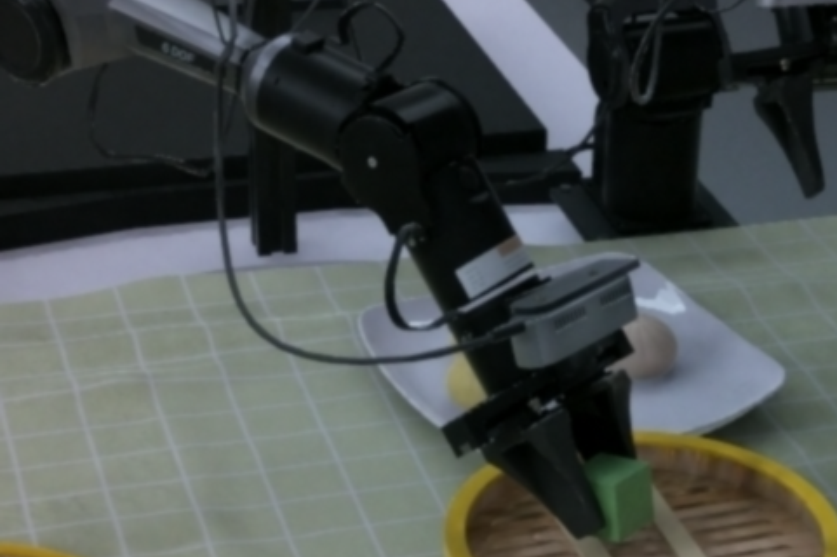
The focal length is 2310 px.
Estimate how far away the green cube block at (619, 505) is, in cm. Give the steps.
Physical span ≈ 4.8 cm
Edge pixels: (615, 456), (623, 539)
Apparent span = √((623 − 615)² + (539 − 456)²) = 83 px
Distance = focal length × physical span / apparent span = 2310 × 4.8 / 83 = 133.6 cm
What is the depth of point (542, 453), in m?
1.252
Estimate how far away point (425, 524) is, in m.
1.377
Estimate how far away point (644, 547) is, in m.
1.290
